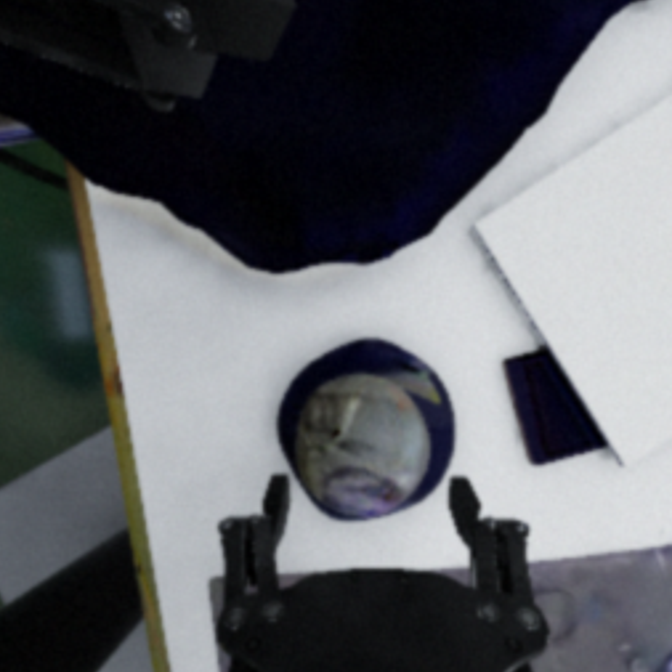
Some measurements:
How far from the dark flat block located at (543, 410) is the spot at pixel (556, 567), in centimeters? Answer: 10.4 cm
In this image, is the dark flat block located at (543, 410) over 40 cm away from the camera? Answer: no
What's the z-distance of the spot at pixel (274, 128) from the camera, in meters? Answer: 0.228 m.
